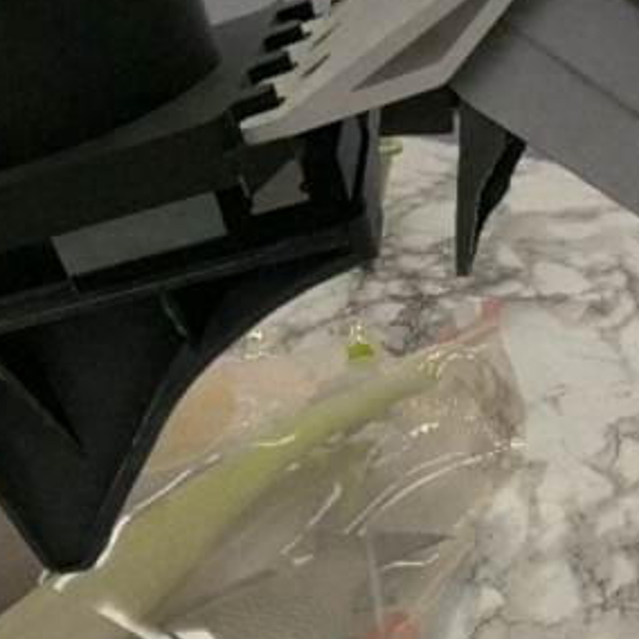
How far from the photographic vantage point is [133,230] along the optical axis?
0.569 feet

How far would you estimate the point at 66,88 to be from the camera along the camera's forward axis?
0.17 metres

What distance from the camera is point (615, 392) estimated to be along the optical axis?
622 mm

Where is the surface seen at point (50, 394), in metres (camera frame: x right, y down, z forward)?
(-0.056, 0.016, 0.221)

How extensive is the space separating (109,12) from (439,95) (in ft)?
1.30

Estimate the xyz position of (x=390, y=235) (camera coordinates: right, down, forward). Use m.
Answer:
(0.050, -0.060, 0.812)

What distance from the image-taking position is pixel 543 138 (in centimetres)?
16.1

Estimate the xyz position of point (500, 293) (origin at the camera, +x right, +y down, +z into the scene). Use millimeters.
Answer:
(116, -16, 733)

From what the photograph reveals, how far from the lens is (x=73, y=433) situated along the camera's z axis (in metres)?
0.23

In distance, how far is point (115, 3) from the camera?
17.2cm

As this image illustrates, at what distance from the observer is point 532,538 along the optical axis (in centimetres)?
48.7

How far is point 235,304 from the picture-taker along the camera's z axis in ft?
0.66

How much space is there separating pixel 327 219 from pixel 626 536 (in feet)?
1.22

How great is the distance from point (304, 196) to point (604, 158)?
1.67 inches

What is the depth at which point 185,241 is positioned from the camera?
17.4 centimetres
